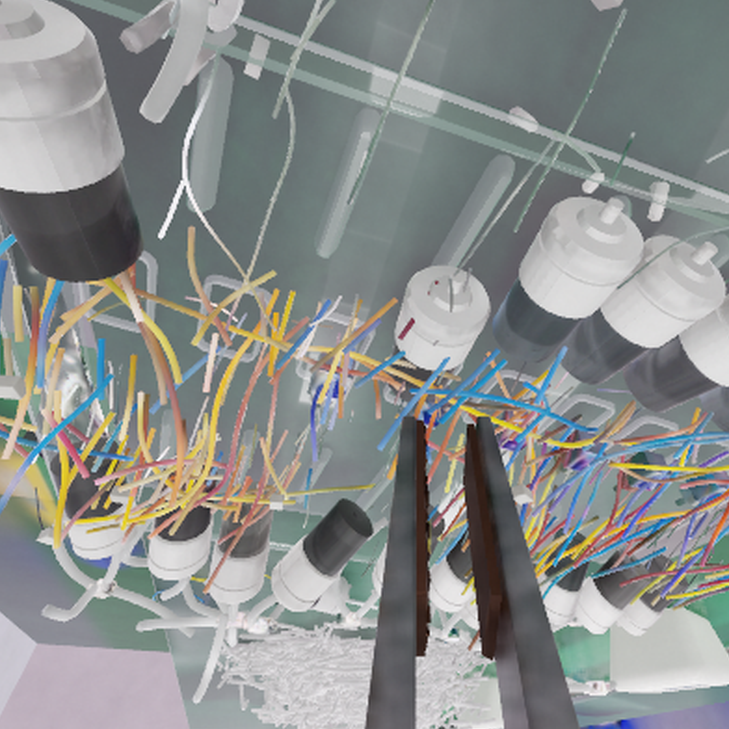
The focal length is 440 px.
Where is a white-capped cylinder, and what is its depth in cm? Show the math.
Pixel: (545, 285)
Endpoints: (530, 247), (598, 308)
Apparent span = √((598 - 530)² + (308 - 247)²) = 91 px
Actual span ≈ 2.6 cm
Distance from the camera = focal length · actual span / apparent span = 440 · 2.6 / 91 = 12.6 cm
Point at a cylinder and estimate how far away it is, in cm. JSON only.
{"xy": [6, 118], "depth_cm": 7.2}
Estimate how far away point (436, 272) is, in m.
0.14
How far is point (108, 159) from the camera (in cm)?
8.8
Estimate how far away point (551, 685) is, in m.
0.07
